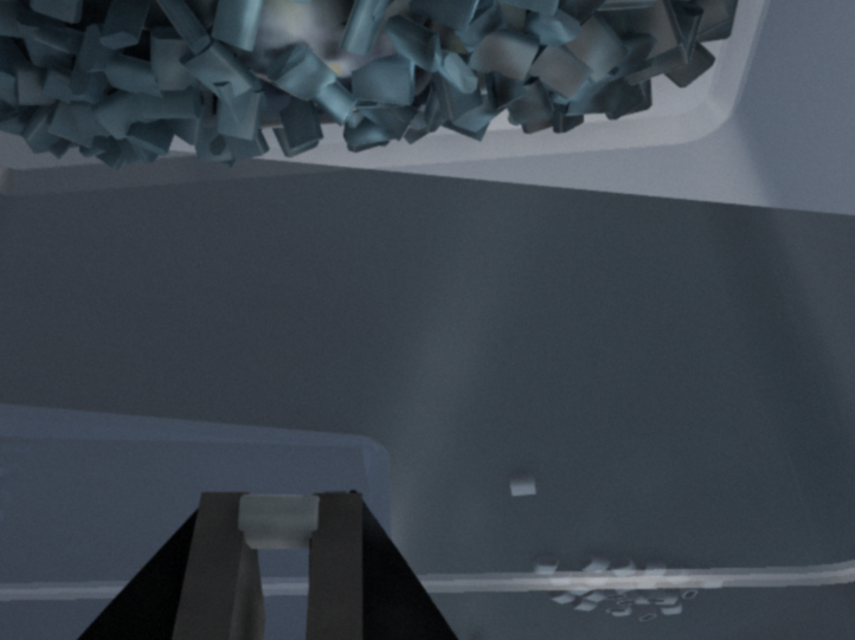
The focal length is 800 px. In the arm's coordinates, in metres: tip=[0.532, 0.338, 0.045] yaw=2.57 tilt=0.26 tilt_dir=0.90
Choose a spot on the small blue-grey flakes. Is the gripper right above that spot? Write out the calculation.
Small blue-grey flakes: at (336, 26)
Where the gripper would land: (324, 120)
Gap right in the picture: about 0.004 m
Gap up in the picture: about 0.027 m
Picture right, in the arm's axes = (cos(yaw), sin(yaw)) = (cos(2.57), sin(2.57)) = (-0.841, 0.541)
Picture up, in the arm's axes = (-sin(yaw), cos(yaw)) = (-0.541, -0.841)
Move = gap right * picture right + gap up * picture up = 0.004 * (-0.841, 0.541) + 0.027 * (-0.541, -0.841) = (-0.018, -0.021) m
Goal = tip + move = (0.532, 0.338) + (-0.018, -0.021) = (0.514, 0.317) m
Distance to move = sqrt((-0.018)^2 + (-0.021)^2) = 0.028 m
Lined up (within 0.02 m)? 0.028 >= 0.02, so no
